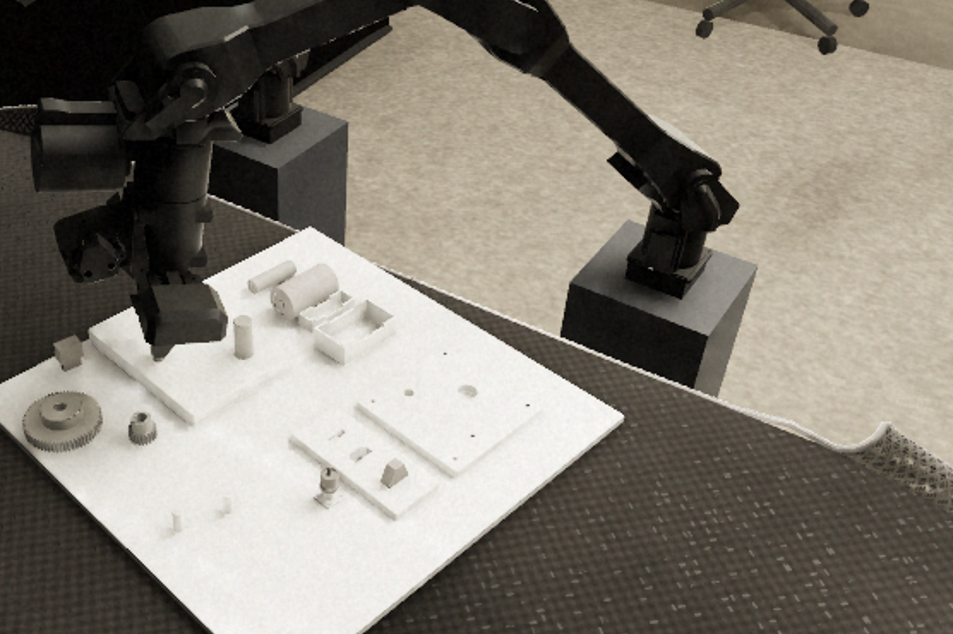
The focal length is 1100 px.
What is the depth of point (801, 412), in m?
2.103
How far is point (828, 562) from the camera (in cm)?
80.4
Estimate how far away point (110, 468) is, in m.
0.858
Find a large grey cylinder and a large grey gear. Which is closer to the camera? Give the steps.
Large grey cylinder: at (311, 293), depth ≈ 100.1 cm
Large grey gear: at (53, 425), depth ≈ 87.3 cm
Depths: 87.3 < 100.1
Closer to the camera: large grey gear
